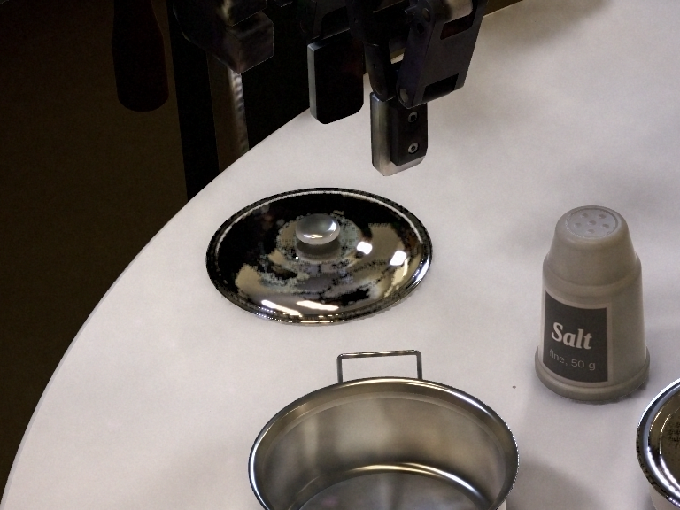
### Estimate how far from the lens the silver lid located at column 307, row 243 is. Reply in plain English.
1.45 meters.

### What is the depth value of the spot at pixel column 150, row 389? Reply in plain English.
About 1.40 meters.

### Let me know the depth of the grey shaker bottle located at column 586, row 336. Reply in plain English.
1.36 meters, roughly.

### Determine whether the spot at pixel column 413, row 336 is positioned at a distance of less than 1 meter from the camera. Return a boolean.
false

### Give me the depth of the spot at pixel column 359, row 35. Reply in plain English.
Around 1.33 meters.

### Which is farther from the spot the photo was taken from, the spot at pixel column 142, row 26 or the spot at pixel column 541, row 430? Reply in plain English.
That's the spot at pixel column 142, row 26.

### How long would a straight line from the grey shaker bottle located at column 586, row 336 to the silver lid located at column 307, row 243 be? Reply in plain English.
Roughly 0.15 meters.

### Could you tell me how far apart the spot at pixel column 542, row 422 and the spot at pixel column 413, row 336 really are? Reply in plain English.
The distance is about 0.08 meters.

